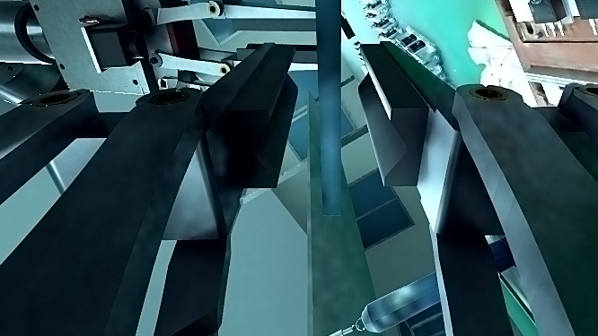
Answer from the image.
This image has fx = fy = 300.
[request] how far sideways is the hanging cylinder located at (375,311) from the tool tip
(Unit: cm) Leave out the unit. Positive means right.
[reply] 6.5
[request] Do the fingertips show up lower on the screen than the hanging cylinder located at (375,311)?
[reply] no
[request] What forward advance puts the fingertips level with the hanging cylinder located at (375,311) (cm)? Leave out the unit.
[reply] 13.6
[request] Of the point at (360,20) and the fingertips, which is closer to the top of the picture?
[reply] the point at (360,20)
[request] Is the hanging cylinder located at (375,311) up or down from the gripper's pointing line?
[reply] down
